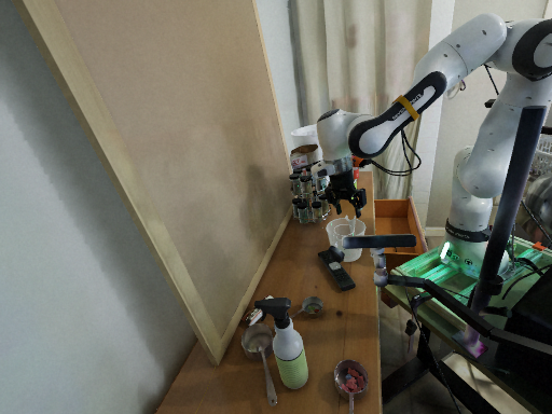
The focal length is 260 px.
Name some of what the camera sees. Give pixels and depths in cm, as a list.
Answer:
- black remote control (340,273): 85.7 cm
- spray bottle (293,350): 53.8 cm
- small measuring cup (319,303): 78.6 cm
- large measuring cup (261,334): 73.3 cm

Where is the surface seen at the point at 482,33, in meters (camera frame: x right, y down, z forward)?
(0.462, -0.387, 0.580)

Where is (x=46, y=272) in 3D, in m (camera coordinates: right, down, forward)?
(-0.386, 0.110, 0.436)

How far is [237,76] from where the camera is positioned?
857mm

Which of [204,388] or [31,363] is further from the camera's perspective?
[204,388]

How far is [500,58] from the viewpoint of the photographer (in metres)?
0.62

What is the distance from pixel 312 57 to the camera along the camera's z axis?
1.80 meters

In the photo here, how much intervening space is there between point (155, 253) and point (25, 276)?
19.0 cm

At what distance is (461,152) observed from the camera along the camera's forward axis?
2.766 ft

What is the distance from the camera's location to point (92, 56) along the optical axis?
0.41 metres

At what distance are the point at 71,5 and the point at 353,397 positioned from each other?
84.8 centimetres

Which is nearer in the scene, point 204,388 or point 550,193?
point 204,388

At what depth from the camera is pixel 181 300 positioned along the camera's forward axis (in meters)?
0.57

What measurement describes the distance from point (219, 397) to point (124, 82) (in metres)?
0.70

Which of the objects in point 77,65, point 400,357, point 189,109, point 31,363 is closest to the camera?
point 77,65

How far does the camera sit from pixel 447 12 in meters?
1.59

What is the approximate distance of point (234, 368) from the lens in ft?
2.17

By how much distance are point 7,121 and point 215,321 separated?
0.57 meters
